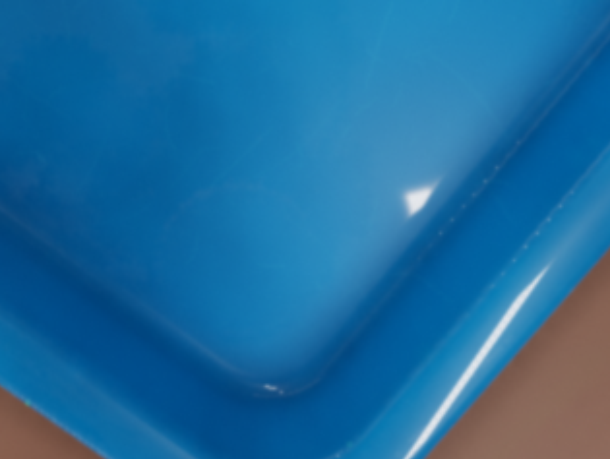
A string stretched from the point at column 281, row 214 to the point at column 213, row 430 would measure 0.060 m.
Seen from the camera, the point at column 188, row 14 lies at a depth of 0.242 m.
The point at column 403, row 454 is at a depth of 0.238 m.
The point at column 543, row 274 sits 0.229 m from the camera.
